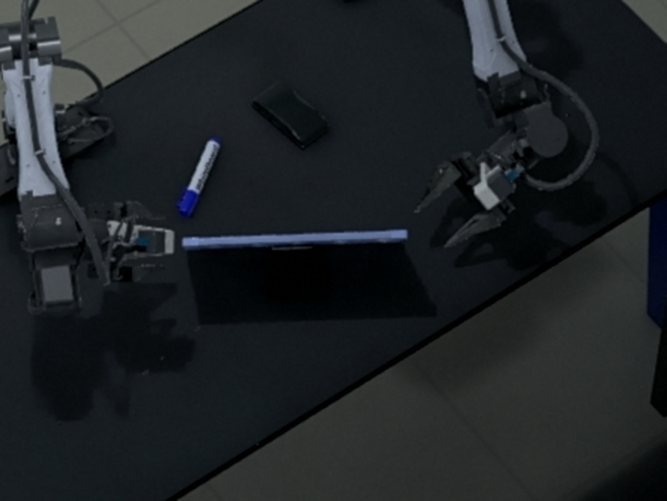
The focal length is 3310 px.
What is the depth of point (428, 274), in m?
4.553
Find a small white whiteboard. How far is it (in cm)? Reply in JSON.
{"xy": [203, 242], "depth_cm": 438.4}
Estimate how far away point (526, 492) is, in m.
5.183
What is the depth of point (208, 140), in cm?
470.6
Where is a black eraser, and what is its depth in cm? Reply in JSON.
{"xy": [296, 121], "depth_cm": 469.4}
